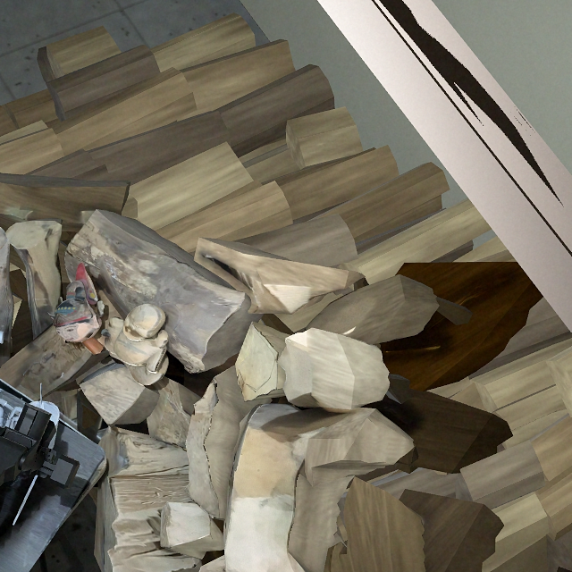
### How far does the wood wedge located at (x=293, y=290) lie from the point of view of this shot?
About 4.40 metres

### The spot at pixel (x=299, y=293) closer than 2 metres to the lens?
No

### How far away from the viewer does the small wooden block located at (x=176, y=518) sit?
About 4.37 metres

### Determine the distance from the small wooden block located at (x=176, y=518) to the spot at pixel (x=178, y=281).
About 0.50 metres

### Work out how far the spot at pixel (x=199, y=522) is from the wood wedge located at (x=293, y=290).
About 0.52 metres

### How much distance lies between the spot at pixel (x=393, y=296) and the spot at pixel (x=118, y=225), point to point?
About 0.63 metres

